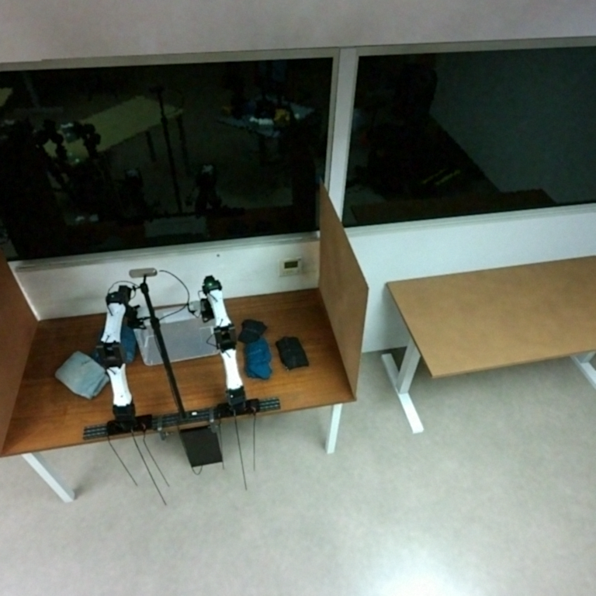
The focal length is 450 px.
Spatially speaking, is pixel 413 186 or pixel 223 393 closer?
pixel 223 393

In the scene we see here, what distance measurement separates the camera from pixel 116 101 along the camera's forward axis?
6.025 feet

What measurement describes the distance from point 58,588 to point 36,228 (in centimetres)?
180.0

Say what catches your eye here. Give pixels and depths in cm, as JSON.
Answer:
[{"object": "folded light blue cloth", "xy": [77, 376], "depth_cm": 221.0}, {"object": "folded black garment", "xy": [296, 354], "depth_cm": 232.5}]

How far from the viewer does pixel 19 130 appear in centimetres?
184.6

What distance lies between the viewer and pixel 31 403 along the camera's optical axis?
214.4 cm

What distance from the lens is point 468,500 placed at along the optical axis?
2591 millimetres

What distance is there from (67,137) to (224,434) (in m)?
1.89

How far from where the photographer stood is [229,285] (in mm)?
2600

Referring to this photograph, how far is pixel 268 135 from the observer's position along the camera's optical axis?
206.1 centimetres

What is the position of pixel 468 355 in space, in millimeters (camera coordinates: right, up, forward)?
(918, -307, 2409)

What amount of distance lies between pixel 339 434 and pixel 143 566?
1308 millimetres

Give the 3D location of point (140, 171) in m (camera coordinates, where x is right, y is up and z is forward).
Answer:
(-0.730, 0.586, 2.066)

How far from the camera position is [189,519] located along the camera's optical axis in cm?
248.7

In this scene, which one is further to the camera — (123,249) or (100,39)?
(123,249)

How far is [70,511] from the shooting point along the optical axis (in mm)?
2506

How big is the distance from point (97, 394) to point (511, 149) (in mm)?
2466
